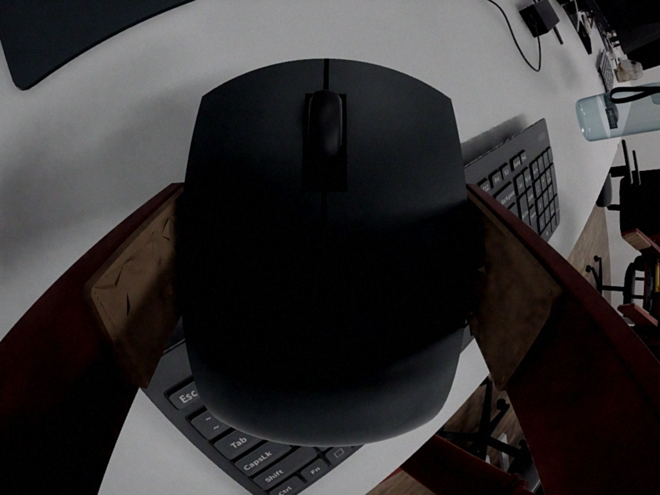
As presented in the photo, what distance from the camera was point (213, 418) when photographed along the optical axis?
126 millimetres

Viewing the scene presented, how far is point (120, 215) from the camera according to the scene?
128 millimetres

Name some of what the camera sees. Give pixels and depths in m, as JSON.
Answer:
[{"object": "clear water bottle", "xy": [597, 111], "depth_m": 0.377}, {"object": "black power adapter", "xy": [543, 8], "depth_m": 0.330}, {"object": "dark grey computer mouse", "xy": [298, 169], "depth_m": 0.053}]

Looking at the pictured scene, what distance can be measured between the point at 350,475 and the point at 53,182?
26.6 cm

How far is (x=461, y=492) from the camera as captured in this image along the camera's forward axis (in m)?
0.476

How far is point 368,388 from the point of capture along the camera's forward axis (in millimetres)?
57

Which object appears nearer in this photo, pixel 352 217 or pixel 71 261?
pixel 352 217

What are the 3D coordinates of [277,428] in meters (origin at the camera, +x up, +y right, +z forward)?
(-0.041, -0.012, 0.063)

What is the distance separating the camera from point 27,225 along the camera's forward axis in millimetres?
103

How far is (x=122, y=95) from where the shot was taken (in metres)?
0.125

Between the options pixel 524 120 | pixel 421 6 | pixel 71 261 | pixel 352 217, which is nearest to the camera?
pixel 352 217

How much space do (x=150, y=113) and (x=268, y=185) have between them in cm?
12.8

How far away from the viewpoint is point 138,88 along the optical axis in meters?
0.128

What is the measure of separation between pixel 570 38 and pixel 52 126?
97.7 centimetres

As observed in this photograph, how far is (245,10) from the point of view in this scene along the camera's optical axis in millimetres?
153

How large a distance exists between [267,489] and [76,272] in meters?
0.180

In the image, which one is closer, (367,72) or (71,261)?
(367,72)

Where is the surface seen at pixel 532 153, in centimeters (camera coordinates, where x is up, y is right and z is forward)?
(9.5, 20.5, 26.3)
